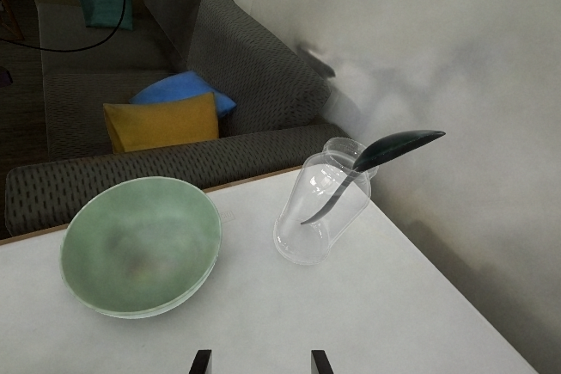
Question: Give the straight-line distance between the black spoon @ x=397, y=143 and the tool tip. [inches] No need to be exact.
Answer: 7 in

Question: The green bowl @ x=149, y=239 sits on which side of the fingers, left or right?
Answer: left

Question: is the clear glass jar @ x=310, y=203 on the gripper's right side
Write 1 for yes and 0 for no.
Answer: 1

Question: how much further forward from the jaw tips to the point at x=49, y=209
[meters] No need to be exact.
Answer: 0.26 m

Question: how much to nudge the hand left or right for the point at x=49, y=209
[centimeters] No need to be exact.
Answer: 32 cm to the left

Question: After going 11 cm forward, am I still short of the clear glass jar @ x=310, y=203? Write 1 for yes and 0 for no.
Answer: 1

